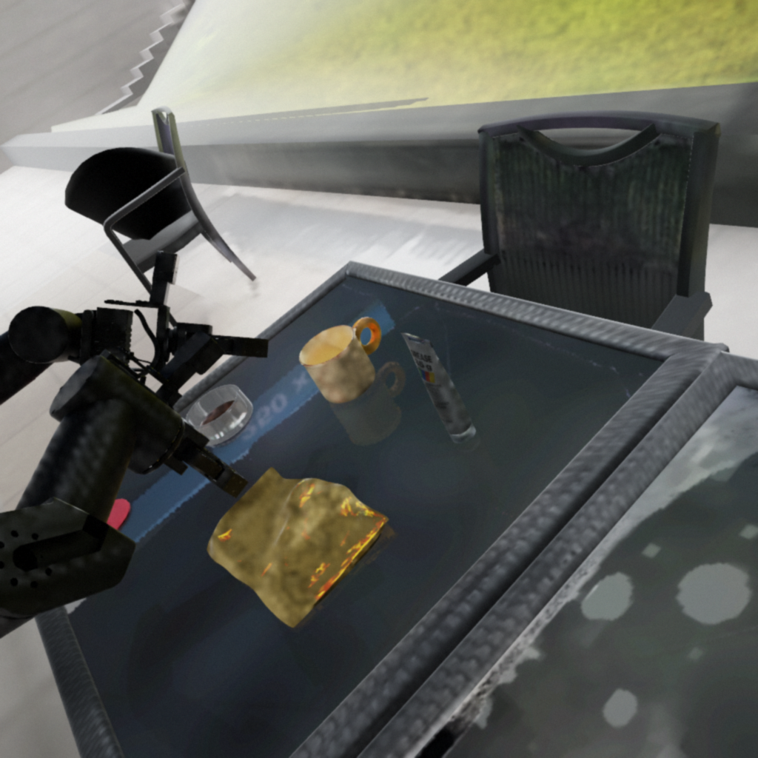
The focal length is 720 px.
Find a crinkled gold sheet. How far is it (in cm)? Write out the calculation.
Location: (289, 577)
Endpoints: (248, 585), (340, 484)
Span in pixels = √((340 − 248)² + (585 − 484)²) = 137 px
Physical span ≈ 16.6 cm
Depth = focal length × physical span ÷ span in pixels = 720 × 16.6 ÷ 137 = 87.2 cm
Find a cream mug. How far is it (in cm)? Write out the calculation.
Location: (326, 357)
Endpoints: (329, 328), (369, 387)
Span in pixels = √((369 − 329)² + (387 − 328)²) = 71 px
Physical span ≈ 11.3 cm
Depth = focal length × physical span ÷ span in pixels = 720 × 11.3 ÷ 71 = 114.6 cm
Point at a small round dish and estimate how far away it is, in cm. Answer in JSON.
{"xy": [230, 414], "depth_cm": 115.7}
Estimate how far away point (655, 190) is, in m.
1.077
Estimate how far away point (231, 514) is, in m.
0.995
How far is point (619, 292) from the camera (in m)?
1.210
